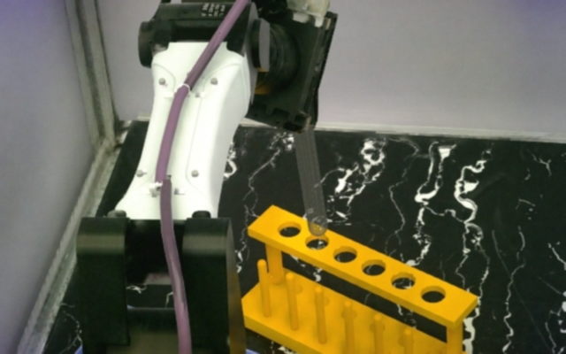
**Compute the depth of the surface at (538,125) in camera coordinates. [m]**
The depth of the surface at (538,125) is 1.85 meters.

**Camera distance of the yellow test tube rack located at (321,314)? [m]**
The yellow test tube rack located at (321,314) is at a depth of 1.55 meters.

**Tell me the distance between the surface at (202,135) and the clear glass tube located at (313,173). [m]**
The actual distance between the surface at (202,135) and the clear glass tube located at (313,173) is close to 0.41 meters.

**I'm trying to figure out how much farther back the surface at (26,171) is than the clear glass tube located at (313,173). Any idea? [m]**
The range offset of the surface at (26,171) beyond the clear glass tube located at (313,173) is 0.23 meters.

